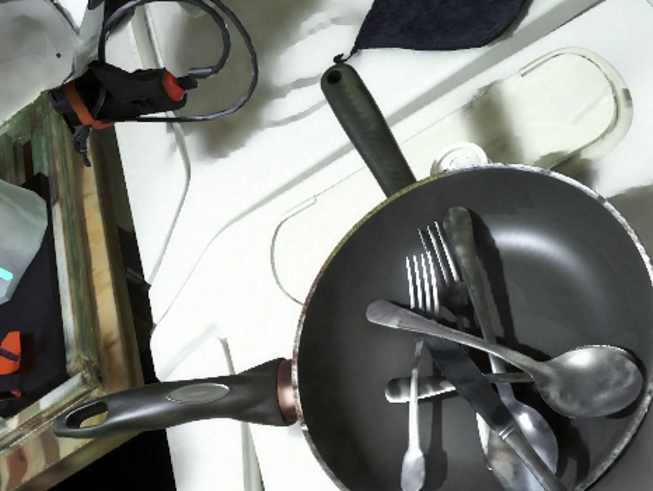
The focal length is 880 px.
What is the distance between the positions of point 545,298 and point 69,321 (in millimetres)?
647

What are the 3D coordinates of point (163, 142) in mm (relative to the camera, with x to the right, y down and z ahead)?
(-175, -110, 945)

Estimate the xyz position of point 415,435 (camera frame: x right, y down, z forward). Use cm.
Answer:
(4.8, 10.3, 47.4)

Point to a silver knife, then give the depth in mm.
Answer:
(489,407), 445 mm

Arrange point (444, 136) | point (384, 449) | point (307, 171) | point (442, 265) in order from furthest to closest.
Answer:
point (307, 171), point (444, 136), point (442, 265), point (384, 449)

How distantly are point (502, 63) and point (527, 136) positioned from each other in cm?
9.3

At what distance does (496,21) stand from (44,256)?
23.89 inches

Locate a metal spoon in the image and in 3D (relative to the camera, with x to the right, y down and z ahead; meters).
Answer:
(597, 375), at (0.138, 0.066, 0.442)

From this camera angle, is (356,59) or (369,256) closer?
(369,256)

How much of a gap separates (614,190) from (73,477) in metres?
1.308

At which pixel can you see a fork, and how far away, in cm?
[411, 473], 46.5 cm

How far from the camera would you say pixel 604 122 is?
0.629m

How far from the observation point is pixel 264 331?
0.716m

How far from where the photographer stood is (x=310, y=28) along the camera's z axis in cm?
86.9

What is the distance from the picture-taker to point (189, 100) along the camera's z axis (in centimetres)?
91.2

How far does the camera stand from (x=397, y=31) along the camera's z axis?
78.5 centimetres

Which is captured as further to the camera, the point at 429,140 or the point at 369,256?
the point at 429,140

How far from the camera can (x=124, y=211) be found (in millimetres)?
2379

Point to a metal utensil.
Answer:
[460, 232]

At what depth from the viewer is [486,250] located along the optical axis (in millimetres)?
518

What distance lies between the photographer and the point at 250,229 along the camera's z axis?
779 millimetres
